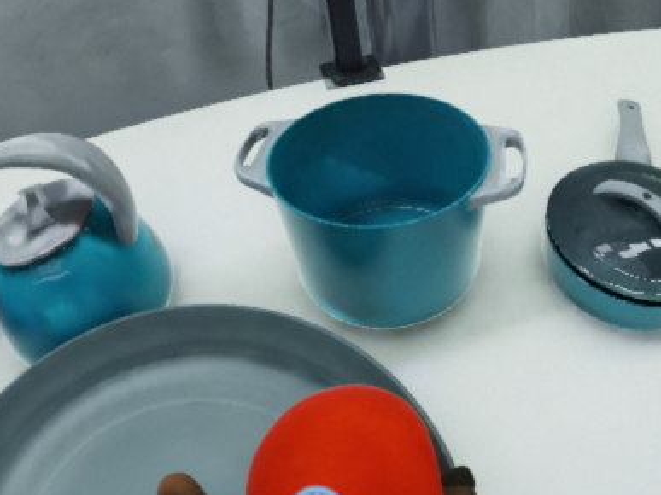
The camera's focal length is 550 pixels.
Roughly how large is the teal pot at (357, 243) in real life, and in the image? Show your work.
True size ≈ 14.0 cm
Opposite edges: (247, 135), (479, 251)
Size in pixels = √((479 − 247)² + (251 − 135)²) = 259 px
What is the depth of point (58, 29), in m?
0.83
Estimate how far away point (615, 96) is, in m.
0.42
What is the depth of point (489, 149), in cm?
25.8
